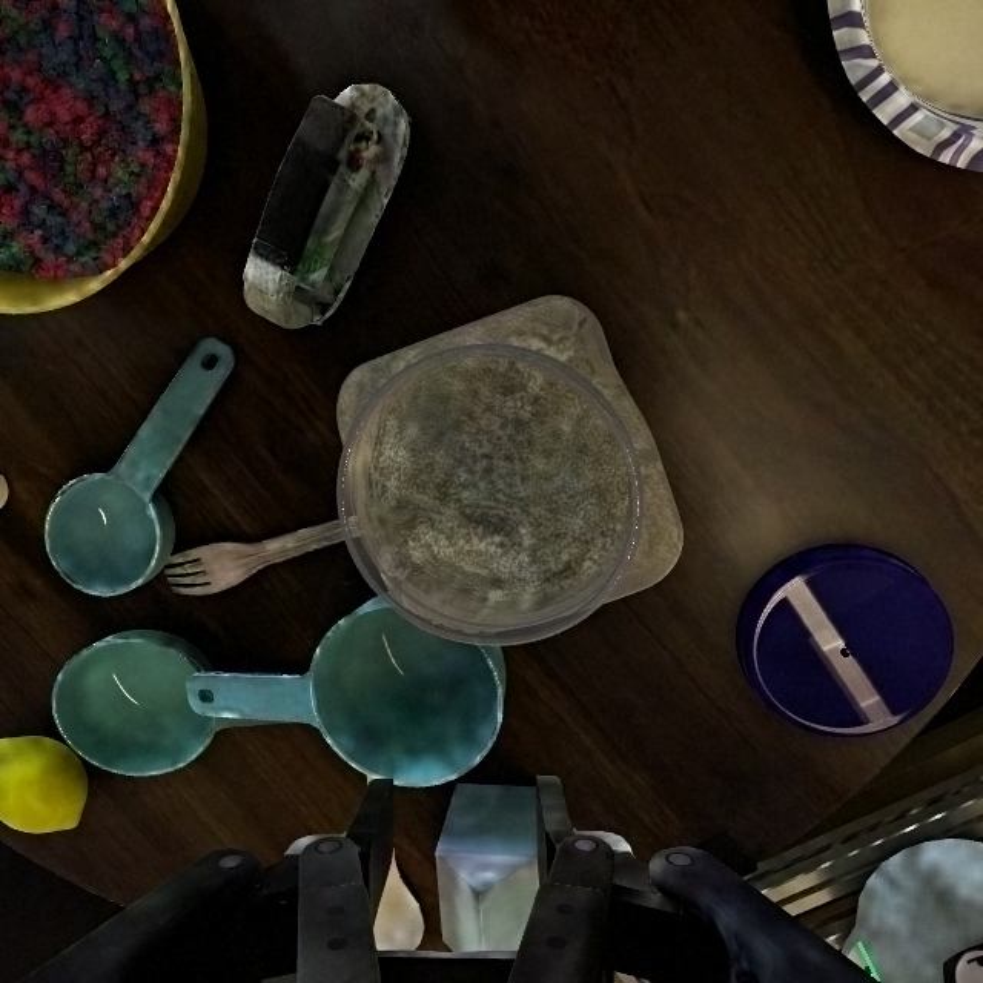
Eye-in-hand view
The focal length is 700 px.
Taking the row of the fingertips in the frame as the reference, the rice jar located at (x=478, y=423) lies above it.
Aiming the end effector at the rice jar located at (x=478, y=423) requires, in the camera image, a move up.
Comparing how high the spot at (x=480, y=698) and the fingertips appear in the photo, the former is higher.
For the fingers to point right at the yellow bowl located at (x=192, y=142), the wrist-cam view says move up.
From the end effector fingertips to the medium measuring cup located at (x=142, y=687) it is 28 centimetres.
